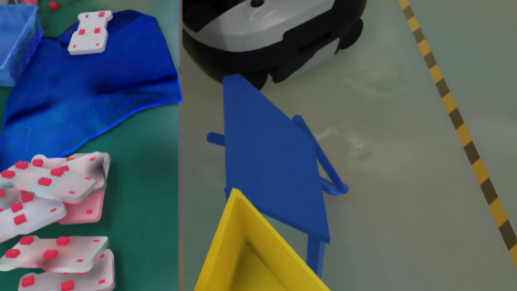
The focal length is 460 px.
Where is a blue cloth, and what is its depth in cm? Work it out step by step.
Location: (132, 68)
Endpoints: (3, 118), (167, 47)
Apparent size = √((167 − 3)² + (118 − 47)²) = 179 px
Actual size ≈ 32.5 cm
Depth = focal length × actual size / apparent size = 460 × 32.5 / 179 = 83.5 cm
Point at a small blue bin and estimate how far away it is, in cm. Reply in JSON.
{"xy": [0, 37], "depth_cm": 97.5}
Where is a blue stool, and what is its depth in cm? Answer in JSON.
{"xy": [267, 176], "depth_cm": 106.9}
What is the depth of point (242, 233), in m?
0.748
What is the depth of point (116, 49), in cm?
90.8
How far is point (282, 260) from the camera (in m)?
0.667
